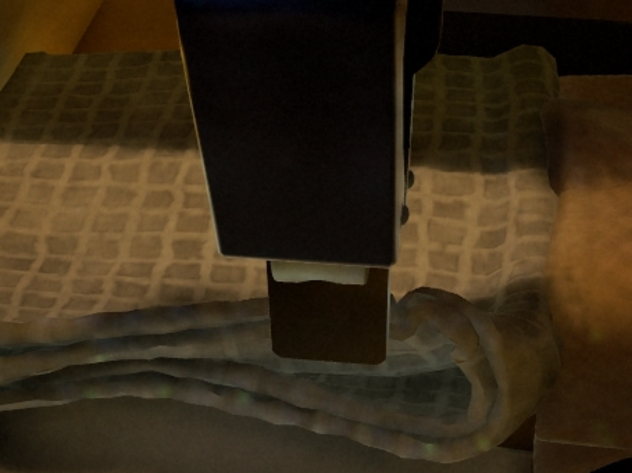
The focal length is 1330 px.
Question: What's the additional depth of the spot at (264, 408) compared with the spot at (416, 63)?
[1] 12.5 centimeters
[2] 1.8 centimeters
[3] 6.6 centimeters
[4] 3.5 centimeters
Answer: 1

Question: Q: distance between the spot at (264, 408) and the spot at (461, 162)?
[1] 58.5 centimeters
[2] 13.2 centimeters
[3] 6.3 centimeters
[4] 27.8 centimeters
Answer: 2

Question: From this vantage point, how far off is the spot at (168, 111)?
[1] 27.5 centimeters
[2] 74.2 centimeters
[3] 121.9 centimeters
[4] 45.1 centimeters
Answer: 4

